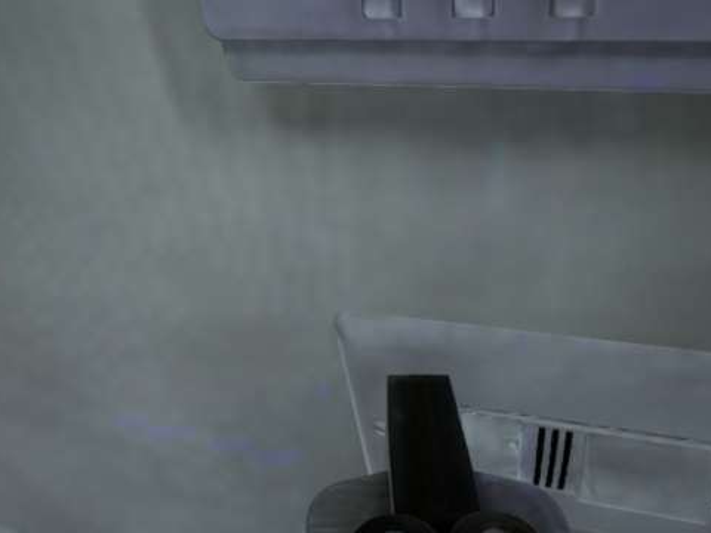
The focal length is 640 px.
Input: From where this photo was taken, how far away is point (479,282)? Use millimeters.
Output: 132
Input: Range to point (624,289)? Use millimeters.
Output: 123
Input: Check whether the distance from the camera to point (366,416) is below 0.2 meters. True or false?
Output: true
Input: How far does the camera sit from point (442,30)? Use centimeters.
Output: 7.2
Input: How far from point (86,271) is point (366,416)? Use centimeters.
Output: 8.3
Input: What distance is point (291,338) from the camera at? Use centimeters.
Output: 16.3
